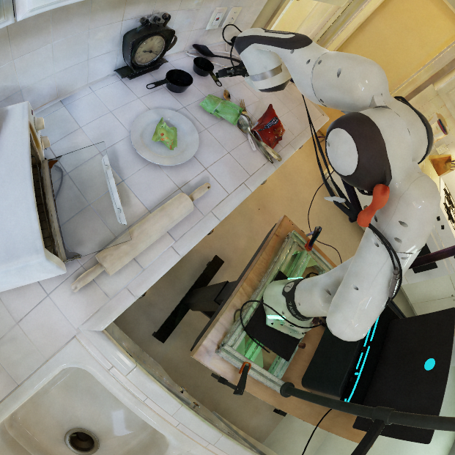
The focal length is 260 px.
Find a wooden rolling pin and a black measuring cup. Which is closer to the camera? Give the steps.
Wooden rolling pin: pixel (148, 230), depth ≈ 58.1 cm
Black measuring cup: pixel (198, 64), depth ≈ 91.8 cm
Compare the depths: 58.1 < 91.8
Closer to the camera: wooden rolling pin
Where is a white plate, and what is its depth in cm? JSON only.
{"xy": [153, 149], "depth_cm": 70.9}
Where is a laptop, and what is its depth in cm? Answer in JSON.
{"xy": [409, 338], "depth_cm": 53.9}
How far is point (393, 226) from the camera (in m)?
0.311
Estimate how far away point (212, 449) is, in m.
0.489
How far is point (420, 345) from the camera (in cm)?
48.6
